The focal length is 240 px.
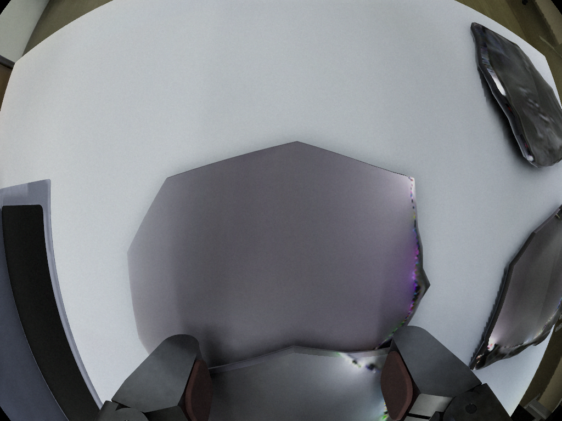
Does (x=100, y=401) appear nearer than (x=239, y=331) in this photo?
No

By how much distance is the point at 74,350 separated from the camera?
0.141 m

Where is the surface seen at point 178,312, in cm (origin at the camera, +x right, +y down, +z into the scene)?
(-6.0, 5.9, 12.0)

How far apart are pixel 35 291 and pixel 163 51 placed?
0.264 m

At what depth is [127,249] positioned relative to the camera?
5.47 inches

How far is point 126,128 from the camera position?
136 millimetres

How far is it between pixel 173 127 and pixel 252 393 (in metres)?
0.170

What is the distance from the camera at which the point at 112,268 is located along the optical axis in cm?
13.9

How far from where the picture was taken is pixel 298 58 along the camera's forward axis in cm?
13.5

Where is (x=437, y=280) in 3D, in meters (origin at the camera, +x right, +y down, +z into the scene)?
(0.113, 0.051, 0.140)

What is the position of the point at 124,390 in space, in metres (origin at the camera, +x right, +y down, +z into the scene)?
(-0.063, 0.072, 0.060)

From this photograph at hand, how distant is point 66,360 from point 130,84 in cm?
28.5

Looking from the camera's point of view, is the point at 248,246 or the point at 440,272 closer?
the point at 248,246

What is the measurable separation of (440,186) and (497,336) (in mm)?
156

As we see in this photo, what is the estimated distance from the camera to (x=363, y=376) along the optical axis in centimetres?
11.0

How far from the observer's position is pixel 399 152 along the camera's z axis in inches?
5.41

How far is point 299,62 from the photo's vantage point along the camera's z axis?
0.135 metres

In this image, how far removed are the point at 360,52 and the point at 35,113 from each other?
313mm

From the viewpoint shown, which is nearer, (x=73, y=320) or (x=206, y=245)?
(x=206, y=245)

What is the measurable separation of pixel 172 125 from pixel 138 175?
0.133ft

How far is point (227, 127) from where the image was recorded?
0.448 feet
